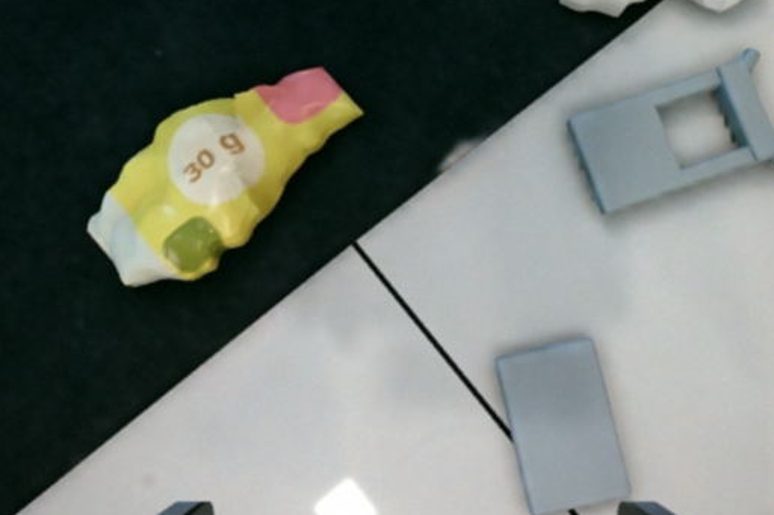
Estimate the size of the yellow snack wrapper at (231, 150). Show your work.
Real size ≈ 13.0 cm
Edge pixels: (119, 274), (307, 69)
Size in pixels = √((307 - 119)² + (274 - 69)²) = 278 px
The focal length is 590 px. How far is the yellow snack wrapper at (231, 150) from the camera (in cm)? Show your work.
Depth = focal length · real size / size in pixels = 590 · 13.0 / 278 = 27.6 cm
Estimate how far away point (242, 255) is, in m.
0.284
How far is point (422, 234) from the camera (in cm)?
28.8
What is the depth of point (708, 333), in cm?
28.3
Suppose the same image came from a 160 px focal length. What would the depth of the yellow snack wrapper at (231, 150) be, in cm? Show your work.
Depth = focal length · real size / size in pixels = 160 · 13.0 / 278 = 7.5 cm
